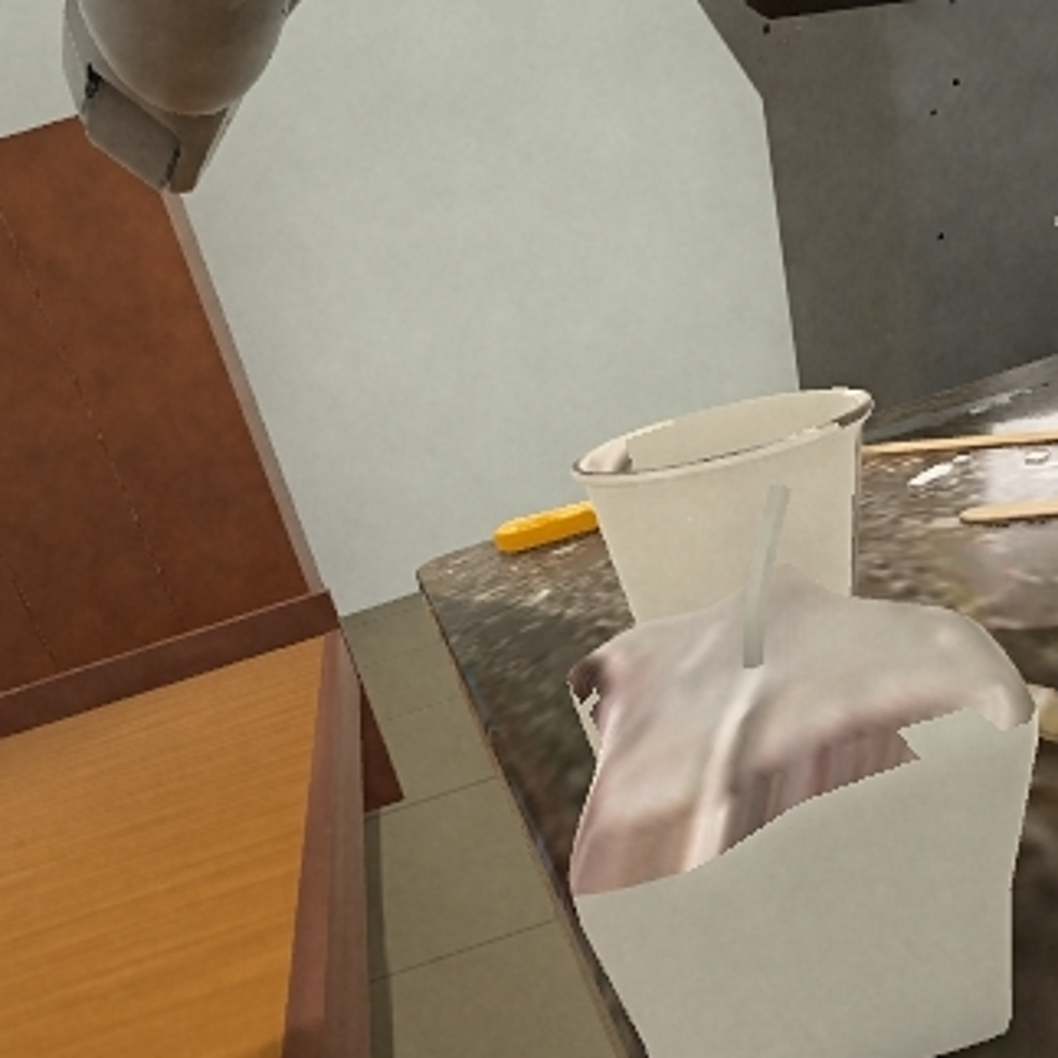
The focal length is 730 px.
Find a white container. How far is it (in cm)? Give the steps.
Position in the image: (827, 781)
Endpoints: (573, 902), (1034, 706)
Apparent size = sqrt((1034 - 573)**2 + (902 - 706)**2) = 501 px
Physical size ~ 4.2 cm
Depth = focal length * physical size / apparent size = 730 * 4.2 / 501 = 6.1 cm
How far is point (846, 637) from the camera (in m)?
0.07
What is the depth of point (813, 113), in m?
0.55
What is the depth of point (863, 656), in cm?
7.1
